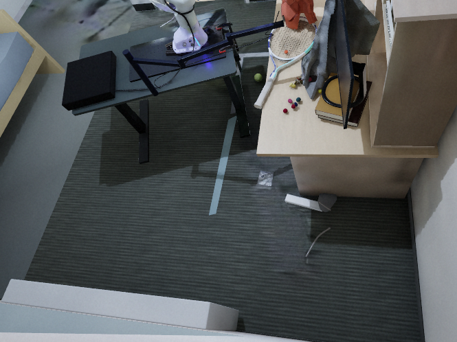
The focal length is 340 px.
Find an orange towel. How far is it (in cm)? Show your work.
Position in the image: (292, 9)
Edge pixels: (281, 7), (313, 0)
Apparent size = √((313 − 281)² + (7 − 0)²) = 33 px
True size ≈ 18.6 cm
Depth = focal length × true size / apparent size = 340 × 18.6 / 33 = 191.6 cm
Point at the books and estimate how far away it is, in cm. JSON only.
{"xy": [319, 109], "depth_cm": 164.3}
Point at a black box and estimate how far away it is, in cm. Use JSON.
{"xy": [83, 83], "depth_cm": 204.6}
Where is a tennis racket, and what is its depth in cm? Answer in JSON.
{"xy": [264, 90], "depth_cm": 183.0}
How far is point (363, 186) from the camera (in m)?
2.08
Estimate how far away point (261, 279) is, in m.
2.10
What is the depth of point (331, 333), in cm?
189.2
